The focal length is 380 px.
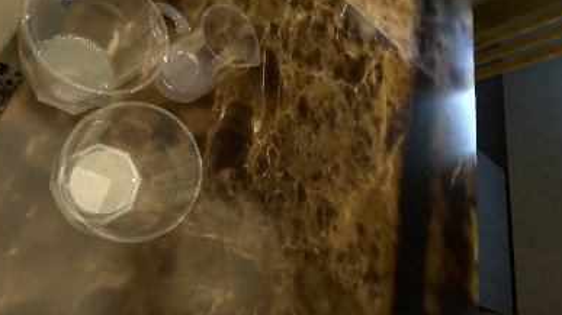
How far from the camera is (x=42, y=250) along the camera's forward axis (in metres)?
0.250

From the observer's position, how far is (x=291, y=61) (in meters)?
0.419

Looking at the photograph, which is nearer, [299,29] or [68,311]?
[68,311]

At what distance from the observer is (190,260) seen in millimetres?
312

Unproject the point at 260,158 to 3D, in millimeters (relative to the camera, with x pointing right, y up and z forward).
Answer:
(-19, 1, 372)

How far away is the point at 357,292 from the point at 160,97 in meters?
0.294

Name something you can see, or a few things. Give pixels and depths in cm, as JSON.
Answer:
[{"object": "clear glass container", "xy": [185, 68], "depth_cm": 27.4}, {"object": "clear glass tumbler", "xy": [86, 25], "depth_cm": 25.8}]

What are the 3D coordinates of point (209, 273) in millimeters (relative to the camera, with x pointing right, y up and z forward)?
(-58, -93, 321)

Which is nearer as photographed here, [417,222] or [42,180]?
[42,180]

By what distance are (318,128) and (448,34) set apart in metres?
0.437

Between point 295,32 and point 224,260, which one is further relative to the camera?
point 295,32

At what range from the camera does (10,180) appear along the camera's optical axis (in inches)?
9.58

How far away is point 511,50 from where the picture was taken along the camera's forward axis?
2.889 feet

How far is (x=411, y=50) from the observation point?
0.599 m

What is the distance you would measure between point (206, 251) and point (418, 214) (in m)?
0.328

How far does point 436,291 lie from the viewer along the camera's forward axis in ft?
1.722

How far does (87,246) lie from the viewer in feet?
0.876

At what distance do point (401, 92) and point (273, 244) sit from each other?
12.74 inches
